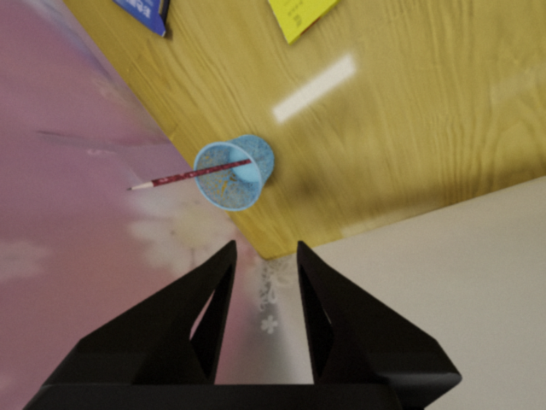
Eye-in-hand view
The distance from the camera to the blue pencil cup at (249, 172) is 30.9 cm.
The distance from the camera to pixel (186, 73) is 25.6 cm.
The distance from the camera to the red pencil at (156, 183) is 18.2 cm.
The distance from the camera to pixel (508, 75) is 19.4 cm.
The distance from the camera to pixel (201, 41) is 23.4 cm.
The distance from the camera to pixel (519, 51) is 18.4 cm.
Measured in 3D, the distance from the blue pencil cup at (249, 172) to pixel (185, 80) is 16.7 cm.
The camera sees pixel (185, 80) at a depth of 26.1 cm.
